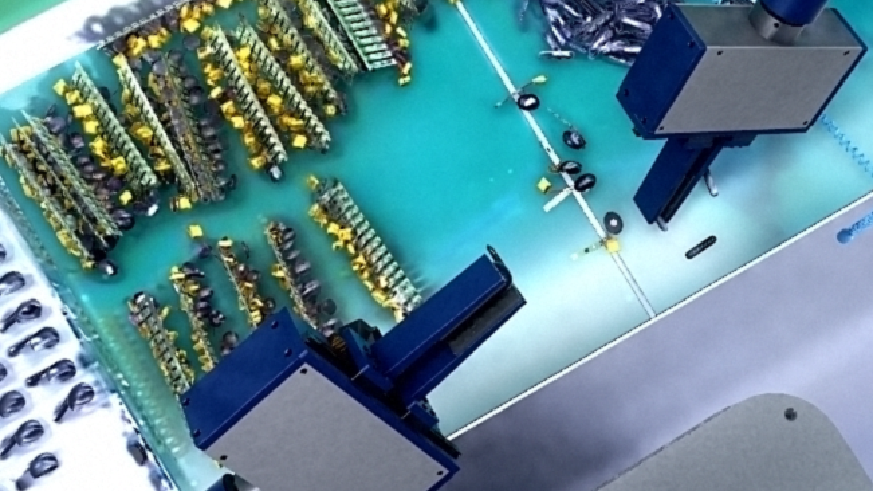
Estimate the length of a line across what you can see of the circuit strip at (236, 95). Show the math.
True size: about 13.6 cm
Edges: (203, 29), (281, 183)
Size in pixels = sqrt((281 - 203)^2 + (183 - 29)^2) = 173 px
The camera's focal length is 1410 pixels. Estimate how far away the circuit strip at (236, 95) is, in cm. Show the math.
Distance = focal length * true size / size in pixels = 1410 * 13.6 / 173 = 110.8 cm
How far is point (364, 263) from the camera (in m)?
1.050
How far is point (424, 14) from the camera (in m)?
1.115
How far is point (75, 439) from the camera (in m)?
1.020
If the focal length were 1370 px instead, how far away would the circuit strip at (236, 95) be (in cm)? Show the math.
Distance = focal length * true size / size in pixels = 1370 * 13.6 / 173 = 107.7 cm
